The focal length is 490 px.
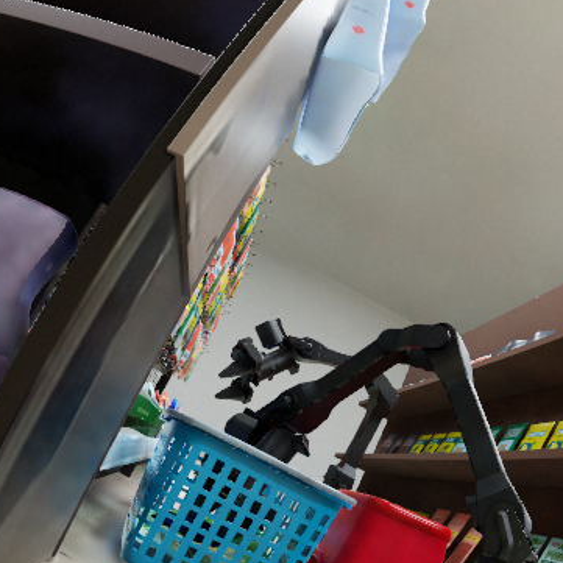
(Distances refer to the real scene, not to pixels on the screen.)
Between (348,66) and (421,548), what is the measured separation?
73.9 cm

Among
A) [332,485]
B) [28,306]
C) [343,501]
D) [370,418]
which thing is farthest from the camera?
[370,418]

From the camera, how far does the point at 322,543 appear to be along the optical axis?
803 mm

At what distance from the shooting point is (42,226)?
0.37 m

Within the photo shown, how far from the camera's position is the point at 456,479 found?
1.97 meters

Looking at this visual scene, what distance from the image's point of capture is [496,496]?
481 mm

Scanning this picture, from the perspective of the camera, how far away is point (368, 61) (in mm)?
500

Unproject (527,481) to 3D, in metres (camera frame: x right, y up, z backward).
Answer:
(0.864, -0.658, -1.437)

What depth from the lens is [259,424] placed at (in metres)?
0.76

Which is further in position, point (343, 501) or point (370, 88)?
point (343, 501)

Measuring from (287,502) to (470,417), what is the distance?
0.839 ft

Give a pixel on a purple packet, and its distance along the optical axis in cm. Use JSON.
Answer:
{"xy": [10, 253], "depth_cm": 36.0}

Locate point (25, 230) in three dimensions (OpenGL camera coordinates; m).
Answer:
(-0.212, 0.046, -0.368)

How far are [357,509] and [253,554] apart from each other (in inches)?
11.61

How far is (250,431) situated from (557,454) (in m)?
0.89

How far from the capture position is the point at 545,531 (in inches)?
49.65

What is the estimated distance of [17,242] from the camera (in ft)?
1.19

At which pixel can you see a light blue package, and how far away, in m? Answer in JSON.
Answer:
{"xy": [343, 53], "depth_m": 0.502}

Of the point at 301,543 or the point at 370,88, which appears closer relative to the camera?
the point at 370,88
